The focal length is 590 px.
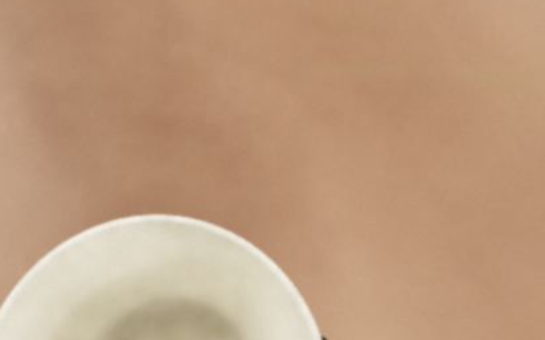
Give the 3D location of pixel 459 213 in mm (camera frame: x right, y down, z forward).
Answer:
(74, 17, 245)

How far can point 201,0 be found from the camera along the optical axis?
0.256 meters

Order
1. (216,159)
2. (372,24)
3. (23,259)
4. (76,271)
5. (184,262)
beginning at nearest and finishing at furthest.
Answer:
(76,271) → (184,262) → (23,259) → (216,159) → (372,24)

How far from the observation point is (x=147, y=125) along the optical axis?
9.31 inches

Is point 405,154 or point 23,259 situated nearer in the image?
point 23,259

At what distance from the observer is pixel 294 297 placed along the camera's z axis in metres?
0.134

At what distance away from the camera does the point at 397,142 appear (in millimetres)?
250

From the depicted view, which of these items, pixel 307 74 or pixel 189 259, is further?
pixel 307 74

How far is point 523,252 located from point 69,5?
8.40 inches

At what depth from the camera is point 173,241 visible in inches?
5.84

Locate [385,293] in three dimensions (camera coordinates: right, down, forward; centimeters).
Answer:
(4.3, 4.7, 23.2)

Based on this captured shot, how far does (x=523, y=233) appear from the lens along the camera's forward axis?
247mm

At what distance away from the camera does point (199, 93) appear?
0.799 feet

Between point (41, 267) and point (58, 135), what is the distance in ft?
0.368

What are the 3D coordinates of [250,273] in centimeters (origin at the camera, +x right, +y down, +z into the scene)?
(-0.6, 2.6, 14.7)

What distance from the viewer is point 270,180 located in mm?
238

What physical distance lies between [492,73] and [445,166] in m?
0.049

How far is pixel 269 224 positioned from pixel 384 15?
0.109m

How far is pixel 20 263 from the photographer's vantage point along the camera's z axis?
0.214 metres

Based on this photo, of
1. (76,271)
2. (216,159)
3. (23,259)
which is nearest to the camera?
(76,271)

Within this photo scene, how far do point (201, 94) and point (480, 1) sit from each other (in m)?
0.134

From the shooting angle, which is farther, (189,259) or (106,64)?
(106,64)
